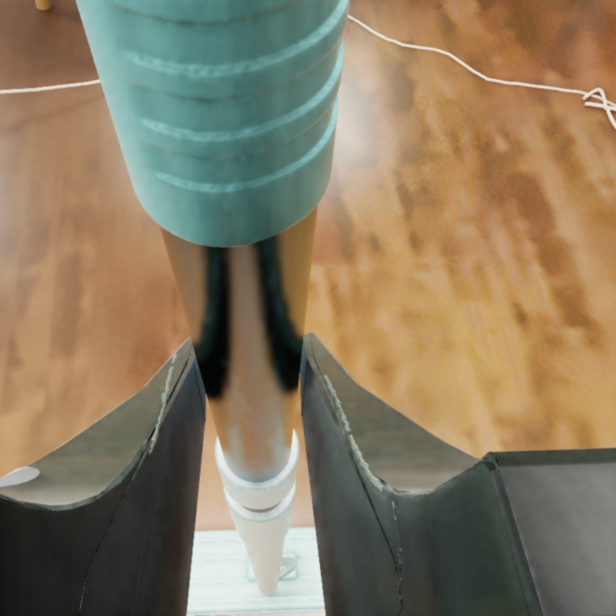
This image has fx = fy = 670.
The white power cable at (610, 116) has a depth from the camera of 1.383 m.
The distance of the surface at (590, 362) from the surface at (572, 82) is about 0.675 m.
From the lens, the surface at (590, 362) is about 1.114 m away.
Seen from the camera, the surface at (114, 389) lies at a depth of 1.090 m.
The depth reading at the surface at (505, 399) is 1.081 m.
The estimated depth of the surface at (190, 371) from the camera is 0.125 m.
